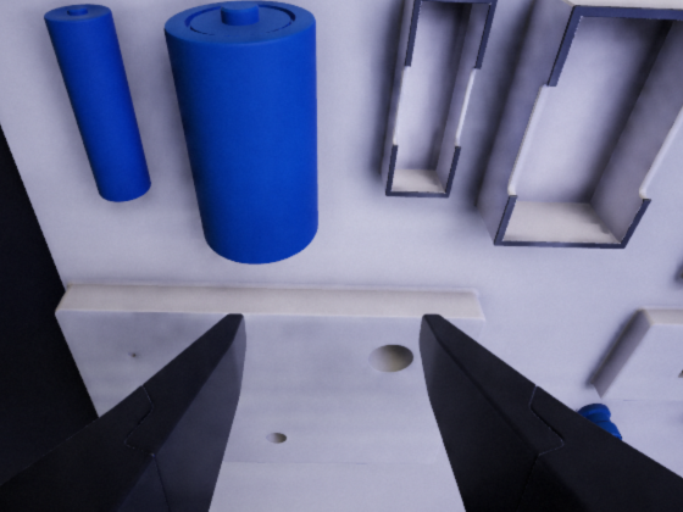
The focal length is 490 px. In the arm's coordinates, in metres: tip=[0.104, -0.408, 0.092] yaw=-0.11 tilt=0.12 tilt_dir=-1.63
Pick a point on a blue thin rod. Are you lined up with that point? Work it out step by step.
Blue thin rod: at (104, 127)
Where the gripper would land: (328, 214)
Error right in the picture ≈ -0.058 m
Error up in the picture ≈ 0.039 m
Picture right, in the arm's axes = (cos(yaw), sin(yaw)) = (cos(-0.11), sin(-0.11)) = (0.994, -0.110)
Picture up, in the arm's axes = (-sin(yaw), cos(yaw)) = (0.110, 0.994)
Move = error right × picture right + error up × picture up = -0.058 × (0.994, -0.110) + 0.039 × (0.110, 0.994) = (-0.053, 0.045) m
Goal = tip + move = (0.104, -0.408) + (-0.053, 0.045) = (0.051, -0.363) m
Distance to move = √((-0.053)² + 0.045²) = 0.070 m
Lined up (within 0.02 m)? 0.070 ≥ 0.02, so no
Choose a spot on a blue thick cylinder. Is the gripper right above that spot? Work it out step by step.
Blue thick cylinder: at (259, 49)
Where the gripper would land: (328, 214)
Error right in the picture ≈ -0.014 m
Error up in the picture ≈ 0.064 m
Picture right, in the arm's axes = (cos(yaw), sin(yaw)) = (cos(-0.11), sin(-0.11)) = (0.994, -0.110)
Picture up, in the arm's axes = (-sin(yaw), cos(yaw)) = (0.110, 0.994)
Move = error right × picture right + error up × picture up = -0.014 × (0.994, -0.110) + 0.064 × (0.110, 0.994) = (-0.007, 0.065) m
Goal = tip + move = (0.104, -0.408) + (-0.007, 0.065) = (0.097, -0.343) m
Distance to move = √((-0.007)² + 0.065²) = 0.065 m
Lined up (within 0.02 m)? 0.065 ≥ 0.02, so no
